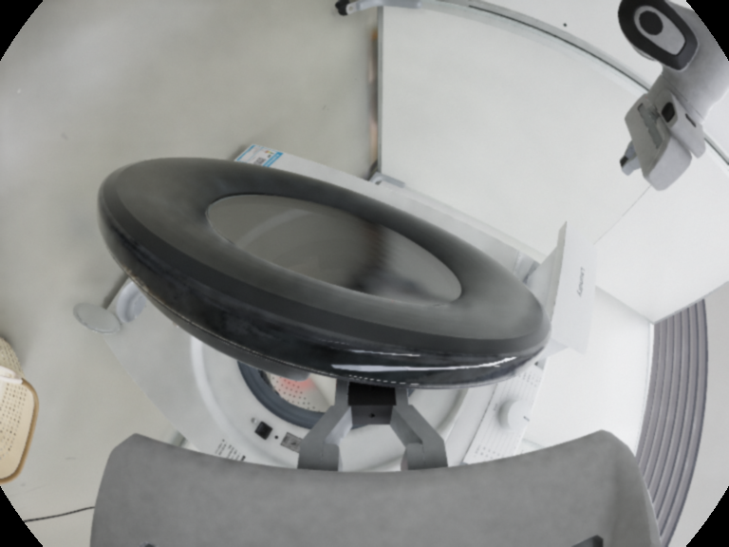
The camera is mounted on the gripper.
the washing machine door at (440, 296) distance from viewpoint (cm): 26
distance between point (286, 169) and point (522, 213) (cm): 106
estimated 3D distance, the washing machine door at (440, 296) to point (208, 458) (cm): 23
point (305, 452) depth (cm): 9
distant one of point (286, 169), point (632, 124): point (286, 169)
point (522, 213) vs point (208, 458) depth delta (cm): 110
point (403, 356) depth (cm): 10
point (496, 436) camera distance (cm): 37
